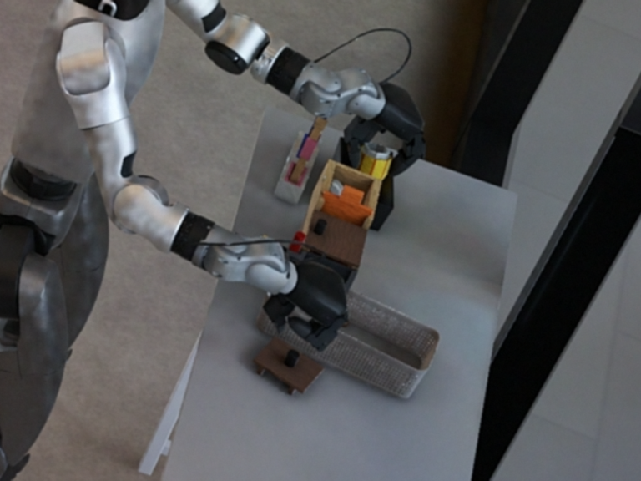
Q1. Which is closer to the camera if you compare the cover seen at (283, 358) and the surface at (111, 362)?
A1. cover seen at (283, 358)

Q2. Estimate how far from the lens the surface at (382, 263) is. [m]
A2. 4.58

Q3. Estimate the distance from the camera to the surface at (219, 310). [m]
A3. 4.37

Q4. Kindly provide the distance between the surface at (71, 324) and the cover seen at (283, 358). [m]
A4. 0.53

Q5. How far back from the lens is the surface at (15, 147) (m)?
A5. 4.35

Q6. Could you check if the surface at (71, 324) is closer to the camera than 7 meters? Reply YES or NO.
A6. YES

